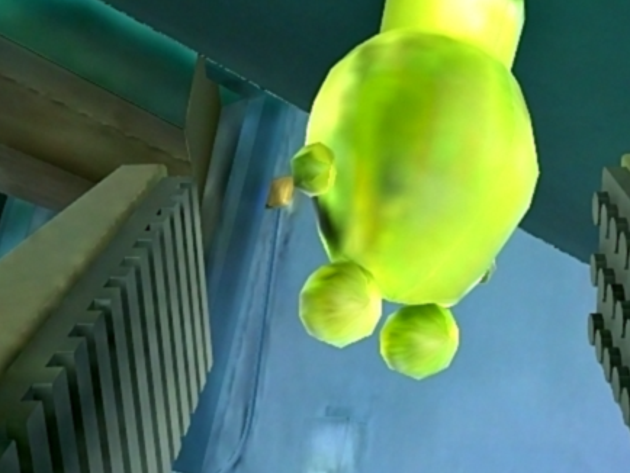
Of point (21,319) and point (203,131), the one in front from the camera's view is point (21,319).
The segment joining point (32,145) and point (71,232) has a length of 1831 millimetres.
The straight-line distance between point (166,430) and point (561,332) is 1172 millimetres.
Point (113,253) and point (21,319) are 15 millimetres apart.
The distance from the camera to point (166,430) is 84 millimetres.
